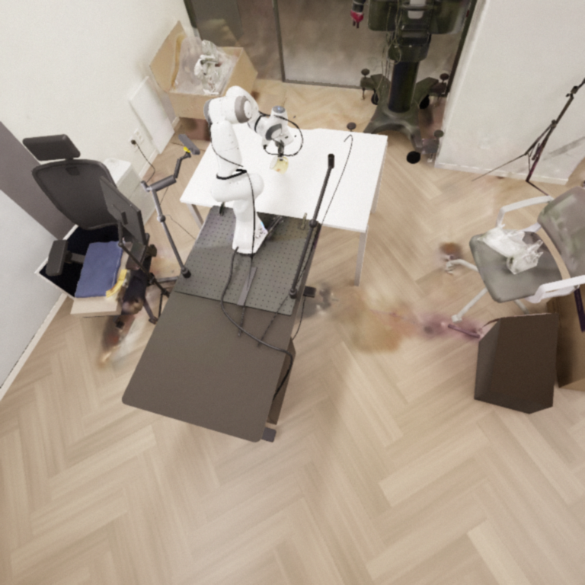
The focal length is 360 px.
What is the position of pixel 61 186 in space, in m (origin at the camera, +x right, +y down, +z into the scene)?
(-1.399, -0.643, 2.161)

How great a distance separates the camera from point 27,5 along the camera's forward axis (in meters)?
2.19

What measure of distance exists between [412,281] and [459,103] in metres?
1.35

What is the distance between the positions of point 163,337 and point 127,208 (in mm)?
654

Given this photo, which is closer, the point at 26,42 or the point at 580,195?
the point at 580,195

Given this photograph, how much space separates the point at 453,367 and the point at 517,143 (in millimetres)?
1820

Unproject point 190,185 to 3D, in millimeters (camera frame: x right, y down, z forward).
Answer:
(-668, -703, 2346)

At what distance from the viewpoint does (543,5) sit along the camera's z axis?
201.0cm

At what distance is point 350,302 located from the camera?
2652 millimetres

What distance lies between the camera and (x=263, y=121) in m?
1.87

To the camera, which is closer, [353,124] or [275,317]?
[275,317]

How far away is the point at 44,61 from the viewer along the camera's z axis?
7.745ft

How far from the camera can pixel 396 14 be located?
242.0 cm

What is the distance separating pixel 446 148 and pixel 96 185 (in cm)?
265.9

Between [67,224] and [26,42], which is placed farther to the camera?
[67,224]

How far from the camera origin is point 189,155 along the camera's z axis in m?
1.91

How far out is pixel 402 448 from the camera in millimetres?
2175

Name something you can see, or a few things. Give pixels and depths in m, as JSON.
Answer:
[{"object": "crumpled bag", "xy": [530, 257], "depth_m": 2.051}, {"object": "black chair", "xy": [90, 212], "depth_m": 2.348}, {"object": "dark box", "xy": [528, 356], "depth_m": 1.975}, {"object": "open carton", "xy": [180, 68], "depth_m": 3.167}, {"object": "gray chair", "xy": [564, 209], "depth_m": 2.032}]
